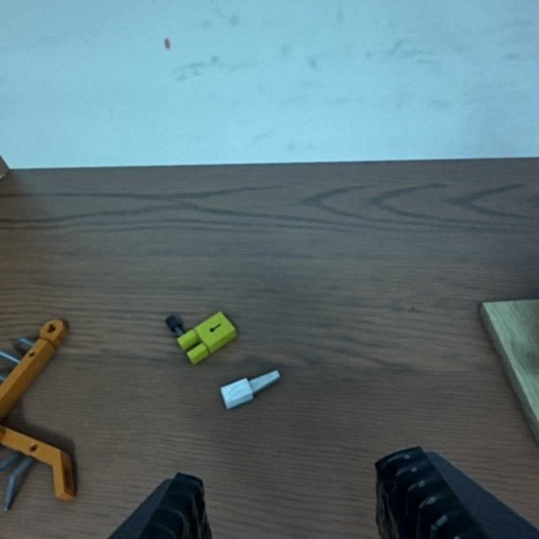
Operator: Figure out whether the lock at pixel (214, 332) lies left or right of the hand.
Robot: left
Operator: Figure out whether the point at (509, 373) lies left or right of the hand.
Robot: right
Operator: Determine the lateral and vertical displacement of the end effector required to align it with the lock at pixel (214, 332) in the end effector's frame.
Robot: 7.3 cm left and 13.6 cm down
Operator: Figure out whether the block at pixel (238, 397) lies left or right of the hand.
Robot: left
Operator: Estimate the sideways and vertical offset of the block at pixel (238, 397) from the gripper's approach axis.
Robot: 4.2 cm left and 16.9 cm down
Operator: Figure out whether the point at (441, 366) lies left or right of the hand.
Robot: right
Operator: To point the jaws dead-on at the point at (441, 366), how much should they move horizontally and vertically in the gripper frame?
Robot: 15.5 cm right and 15.2 cm down
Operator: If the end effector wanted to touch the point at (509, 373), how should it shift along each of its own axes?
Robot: 21.1 cm right, 14.8 cm down and 27.1 cm forward
